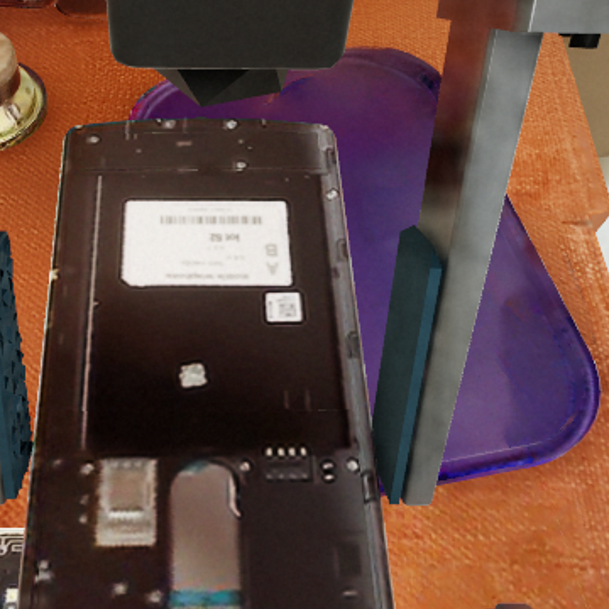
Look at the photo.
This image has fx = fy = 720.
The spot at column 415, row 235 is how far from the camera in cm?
14.2 cm
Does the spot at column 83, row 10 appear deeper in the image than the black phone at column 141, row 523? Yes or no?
yes
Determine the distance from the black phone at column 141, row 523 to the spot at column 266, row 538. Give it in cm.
2.6 cm
